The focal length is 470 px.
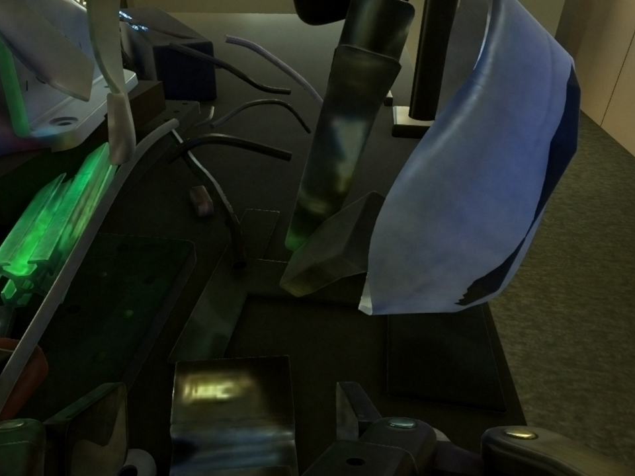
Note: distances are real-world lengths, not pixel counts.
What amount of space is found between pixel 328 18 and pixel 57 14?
0.735 feet

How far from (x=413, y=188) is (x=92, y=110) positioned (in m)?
0.268

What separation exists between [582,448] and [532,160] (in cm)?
5.7

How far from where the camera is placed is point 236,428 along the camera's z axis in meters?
0.159

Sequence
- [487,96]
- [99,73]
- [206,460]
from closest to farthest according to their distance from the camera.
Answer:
1. [487,96]
2. [206,460]
3. [99,73]

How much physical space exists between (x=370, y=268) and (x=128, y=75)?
34.1 centimetres

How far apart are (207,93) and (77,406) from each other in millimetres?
459

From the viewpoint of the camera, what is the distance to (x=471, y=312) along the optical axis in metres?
0.230

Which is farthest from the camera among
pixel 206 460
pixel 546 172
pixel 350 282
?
pixel 350 282

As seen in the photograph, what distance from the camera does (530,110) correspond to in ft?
0.323

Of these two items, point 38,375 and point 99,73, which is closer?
point 38,375

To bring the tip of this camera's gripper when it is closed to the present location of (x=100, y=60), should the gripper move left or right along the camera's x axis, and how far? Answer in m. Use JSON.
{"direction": "left", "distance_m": 0.083}

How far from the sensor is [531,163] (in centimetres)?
10.5

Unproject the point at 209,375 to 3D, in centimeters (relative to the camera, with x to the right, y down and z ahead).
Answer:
(-4.0, 5.1, 17.0)

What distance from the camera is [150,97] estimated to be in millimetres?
367

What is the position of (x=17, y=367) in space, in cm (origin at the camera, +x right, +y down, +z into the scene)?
(-10.3, 4.5, 15.3)

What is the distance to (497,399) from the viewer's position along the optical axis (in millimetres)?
187

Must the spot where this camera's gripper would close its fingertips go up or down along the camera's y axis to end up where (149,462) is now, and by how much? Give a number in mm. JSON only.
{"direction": "down", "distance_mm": 27}

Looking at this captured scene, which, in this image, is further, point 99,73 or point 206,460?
point 99,73

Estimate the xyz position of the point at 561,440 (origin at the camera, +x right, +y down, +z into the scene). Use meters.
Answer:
(0.040, 0.033, 0.080)

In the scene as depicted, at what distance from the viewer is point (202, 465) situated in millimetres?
156

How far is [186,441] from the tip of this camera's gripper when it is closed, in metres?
0.039

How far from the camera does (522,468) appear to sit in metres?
0.075

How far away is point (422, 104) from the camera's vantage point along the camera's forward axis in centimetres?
42.9

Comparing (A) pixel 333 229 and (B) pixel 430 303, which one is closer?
(B) pixel 430 303

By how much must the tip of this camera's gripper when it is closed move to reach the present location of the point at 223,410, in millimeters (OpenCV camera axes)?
(-9, 10, 29)

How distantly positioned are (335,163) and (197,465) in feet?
0.388
